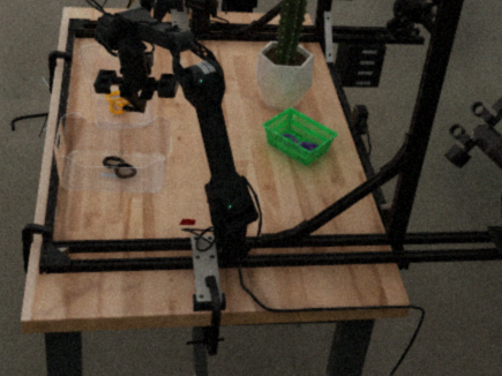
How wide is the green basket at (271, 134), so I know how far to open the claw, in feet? 0.5
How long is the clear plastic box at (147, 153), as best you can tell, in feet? 0.9
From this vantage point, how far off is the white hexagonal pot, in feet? 7.1
